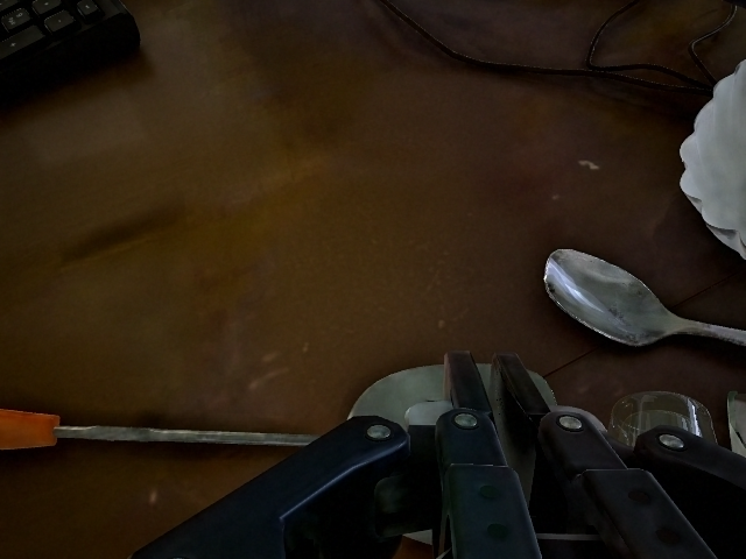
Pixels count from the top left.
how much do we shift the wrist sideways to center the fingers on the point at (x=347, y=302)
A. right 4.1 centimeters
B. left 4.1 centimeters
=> B
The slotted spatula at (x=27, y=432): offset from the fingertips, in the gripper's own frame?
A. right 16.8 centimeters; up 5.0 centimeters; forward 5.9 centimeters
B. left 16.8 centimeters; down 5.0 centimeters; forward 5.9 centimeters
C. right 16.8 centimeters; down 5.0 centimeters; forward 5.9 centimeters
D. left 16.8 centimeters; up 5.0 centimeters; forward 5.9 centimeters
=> B
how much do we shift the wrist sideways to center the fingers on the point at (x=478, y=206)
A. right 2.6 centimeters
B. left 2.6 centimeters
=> A
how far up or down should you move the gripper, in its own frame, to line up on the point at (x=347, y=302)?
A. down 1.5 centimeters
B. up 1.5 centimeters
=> A
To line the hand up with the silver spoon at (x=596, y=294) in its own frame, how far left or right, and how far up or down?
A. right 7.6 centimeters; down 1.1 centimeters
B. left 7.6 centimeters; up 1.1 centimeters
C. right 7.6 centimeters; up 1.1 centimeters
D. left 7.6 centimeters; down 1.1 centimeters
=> A
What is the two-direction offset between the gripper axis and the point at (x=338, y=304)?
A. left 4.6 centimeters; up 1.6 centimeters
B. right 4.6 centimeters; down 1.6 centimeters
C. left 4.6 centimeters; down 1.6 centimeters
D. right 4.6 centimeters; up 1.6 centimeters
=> C
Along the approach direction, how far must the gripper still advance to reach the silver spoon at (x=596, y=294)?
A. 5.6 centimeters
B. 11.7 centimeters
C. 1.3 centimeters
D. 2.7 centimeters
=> B
